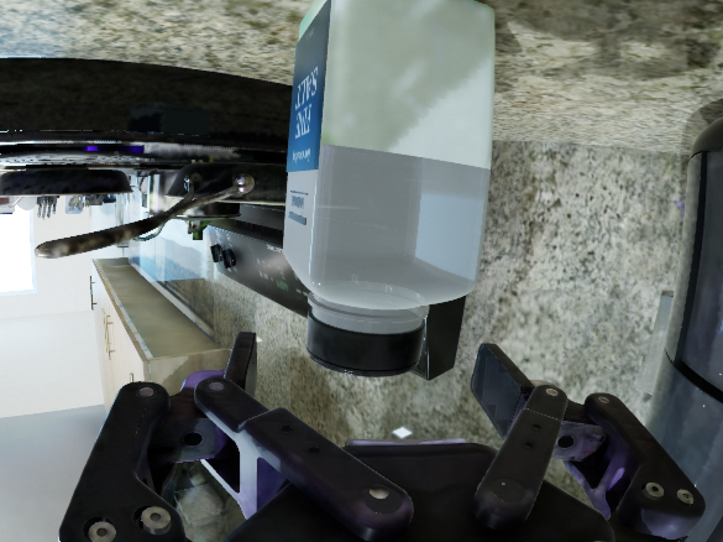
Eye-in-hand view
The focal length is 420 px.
To point directly at the black frying pan at pixel (x=190, y=181), which way does the arm need to shift in the wrist camera view, upward or downward?
[a] up
[b] down
a
Are the gripper fingertips closer than 20 inches to pixel (x=52, y=119)?
[a] Yes
[b] No
a
L/R offset to pixel (x=181, y=16) from the tips?
[a] left by 4 inches
[b] right by 4 inches
a
